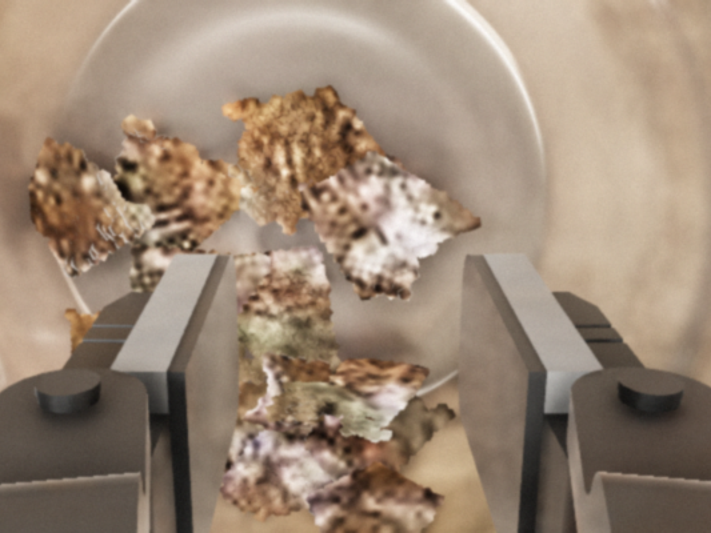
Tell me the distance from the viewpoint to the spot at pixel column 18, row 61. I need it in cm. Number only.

13.6

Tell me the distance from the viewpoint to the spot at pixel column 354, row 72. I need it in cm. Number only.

14.8

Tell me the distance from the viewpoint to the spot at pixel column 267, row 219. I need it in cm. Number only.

15.0

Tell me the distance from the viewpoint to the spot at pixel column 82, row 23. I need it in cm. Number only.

14.1

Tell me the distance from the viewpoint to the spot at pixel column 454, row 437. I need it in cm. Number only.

15.8

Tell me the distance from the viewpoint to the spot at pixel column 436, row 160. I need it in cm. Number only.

15.2

